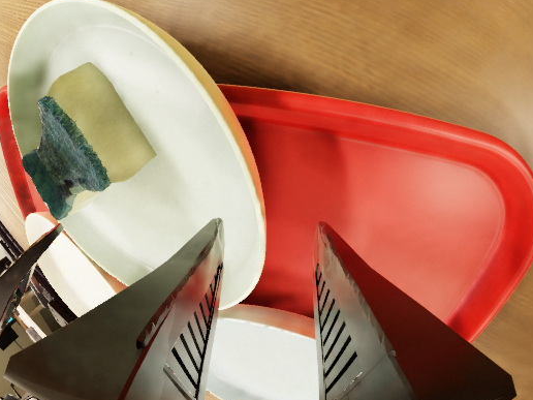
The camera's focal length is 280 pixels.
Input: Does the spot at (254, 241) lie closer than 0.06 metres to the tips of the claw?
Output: Yep.
